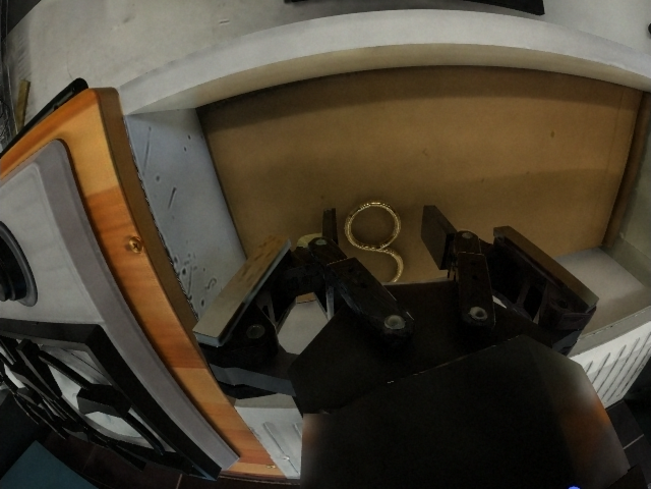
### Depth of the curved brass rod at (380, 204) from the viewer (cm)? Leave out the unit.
17.5

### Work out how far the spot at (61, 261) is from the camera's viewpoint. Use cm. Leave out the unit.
8.3

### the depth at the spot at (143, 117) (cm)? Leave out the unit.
9.7

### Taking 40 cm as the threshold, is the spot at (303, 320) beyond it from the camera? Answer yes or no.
No

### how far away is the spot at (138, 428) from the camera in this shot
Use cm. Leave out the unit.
11.1

